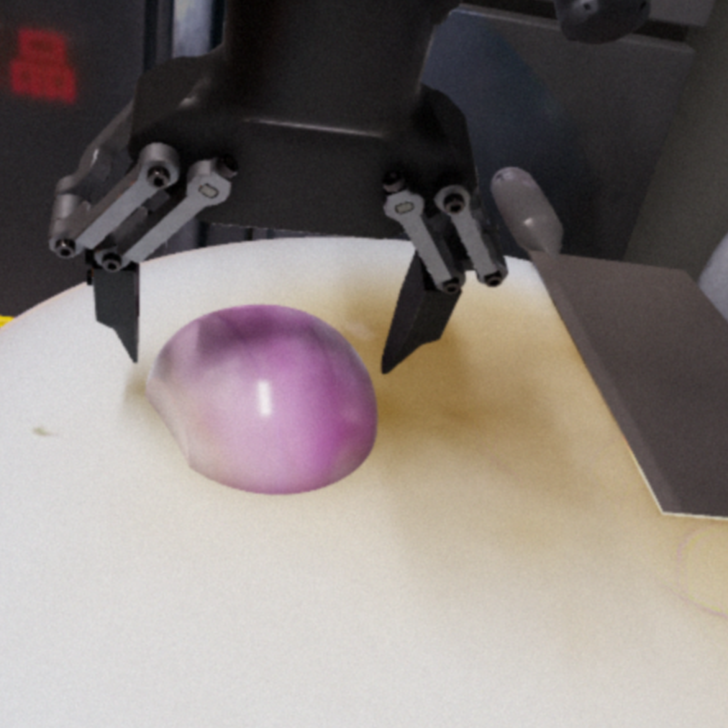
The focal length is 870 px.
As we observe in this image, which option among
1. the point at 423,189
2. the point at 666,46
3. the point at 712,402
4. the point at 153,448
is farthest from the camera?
the point at 666,46

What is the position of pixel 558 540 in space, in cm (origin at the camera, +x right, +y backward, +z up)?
(6.6, -29.6, -6.0)

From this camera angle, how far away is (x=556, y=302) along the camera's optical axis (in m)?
0.44

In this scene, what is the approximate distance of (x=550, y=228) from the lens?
0.50 m

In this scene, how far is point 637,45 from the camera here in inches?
46.97

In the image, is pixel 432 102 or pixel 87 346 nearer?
pixel 432 102

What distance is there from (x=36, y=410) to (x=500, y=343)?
0.20 meters

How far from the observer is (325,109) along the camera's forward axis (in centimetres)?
19.6

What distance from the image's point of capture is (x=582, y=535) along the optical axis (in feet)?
0.99

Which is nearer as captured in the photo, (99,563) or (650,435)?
(99,563)

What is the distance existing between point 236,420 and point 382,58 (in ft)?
0.45

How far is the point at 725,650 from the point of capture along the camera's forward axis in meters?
0.27

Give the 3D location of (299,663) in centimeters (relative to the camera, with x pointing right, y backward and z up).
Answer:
(-1.8, -23.7, -8.1)

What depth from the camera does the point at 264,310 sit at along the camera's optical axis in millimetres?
318

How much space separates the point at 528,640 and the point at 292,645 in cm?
7.0

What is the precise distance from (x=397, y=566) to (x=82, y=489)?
0.10 metres

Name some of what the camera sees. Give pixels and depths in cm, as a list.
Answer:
- peeled red onion (228,397): 28.9 cm
- steel cleaver (679,436): 35.6 cm

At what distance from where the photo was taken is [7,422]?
0.30 metres
